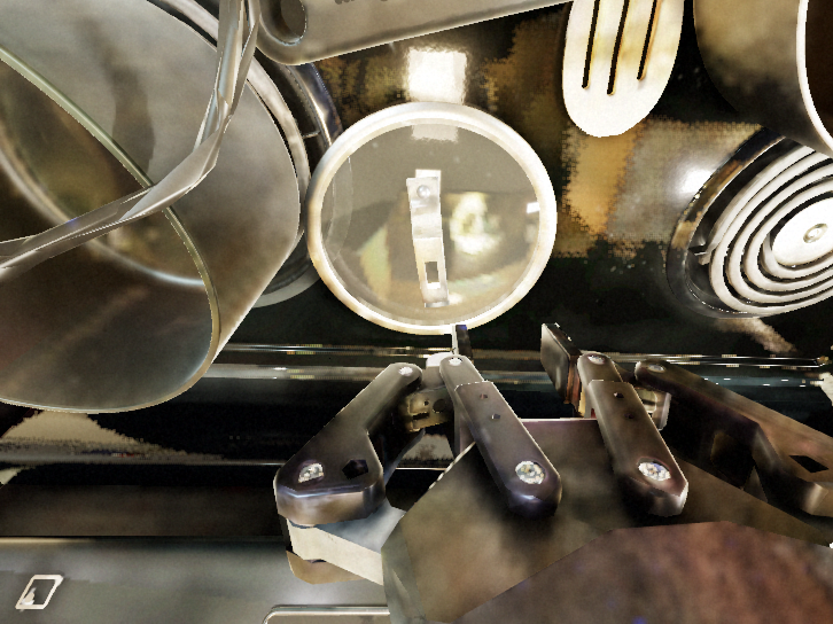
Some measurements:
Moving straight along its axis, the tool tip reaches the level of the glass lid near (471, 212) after 6 cm.
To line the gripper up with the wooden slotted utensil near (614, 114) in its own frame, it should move 7 cm to the right and 12 cm up.
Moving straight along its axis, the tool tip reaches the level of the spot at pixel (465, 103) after 6 cm.
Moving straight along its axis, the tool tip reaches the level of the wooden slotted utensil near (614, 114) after 6 cm.
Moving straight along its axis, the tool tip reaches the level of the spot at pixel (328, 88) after 6 cm.
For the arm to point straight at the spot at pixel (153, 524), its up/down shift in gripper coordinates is 16 cm down.
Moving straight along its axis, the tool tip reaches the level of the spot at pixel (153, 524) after 3 cm.
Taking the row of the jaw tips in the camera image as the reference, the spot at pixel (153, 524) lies below it.
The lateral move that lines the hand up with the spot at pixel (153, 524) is 25 cm to the left.
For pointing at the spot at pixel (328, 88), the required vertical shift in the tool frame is up.
